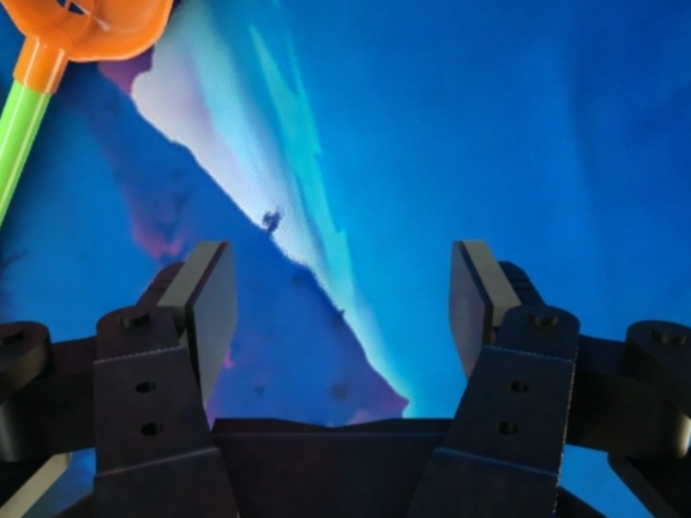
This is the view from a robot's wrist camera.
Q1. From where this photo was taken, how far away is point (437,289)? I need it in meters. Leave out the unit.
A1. 0.429

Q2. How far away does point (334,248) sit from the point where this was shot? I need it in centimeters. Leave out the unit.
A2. 41.9

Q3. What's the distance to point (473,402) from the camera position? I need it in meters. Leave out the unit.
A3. 0.079

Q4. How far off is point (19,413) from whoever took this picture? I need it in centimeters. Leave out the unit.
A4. 10.4

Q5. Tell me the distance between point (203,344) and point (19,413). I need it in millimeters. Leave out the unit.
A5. 33

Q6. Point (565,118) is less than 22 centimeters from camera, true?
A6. nope

